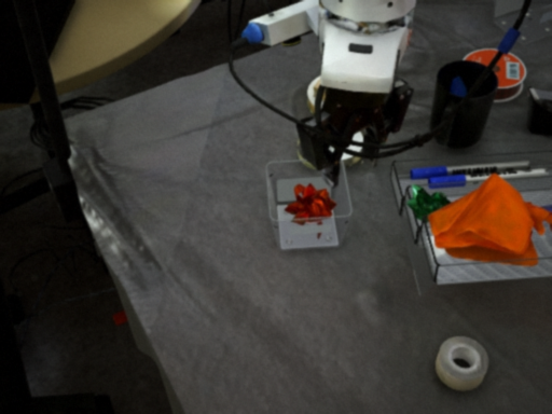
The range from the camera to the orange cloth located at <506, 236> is 723 mm.
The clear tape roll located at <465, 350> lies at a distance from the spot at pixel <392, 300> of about 107 mm.
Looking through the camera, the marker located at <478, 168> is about 950 mm away.
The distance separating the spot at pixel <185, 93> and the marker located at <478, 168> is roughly 464 mm.
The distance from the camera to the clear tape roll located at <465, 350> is 771 mm.
